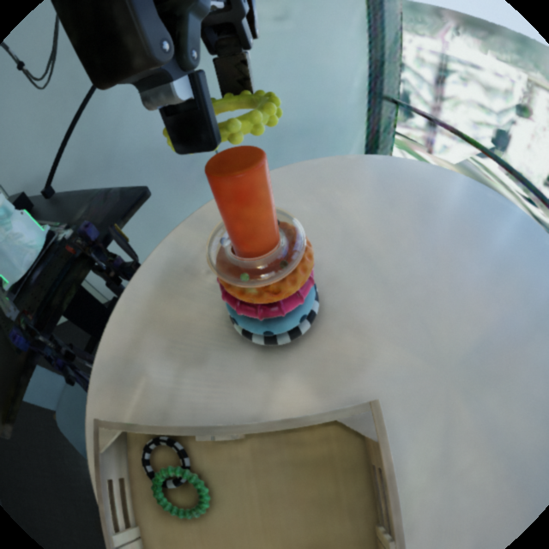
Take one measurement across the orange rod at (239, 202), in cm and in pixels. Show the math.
True size ≈ 3.7 cm
Edge pixels: (217, 206), (273, 197)
Size in the image = √((273 - 217)² + (206 - 197)²) = 57 px
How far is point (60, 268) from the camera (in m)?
0.357
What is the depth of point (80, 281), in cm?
36.5
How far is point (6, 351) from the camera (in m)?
0.271
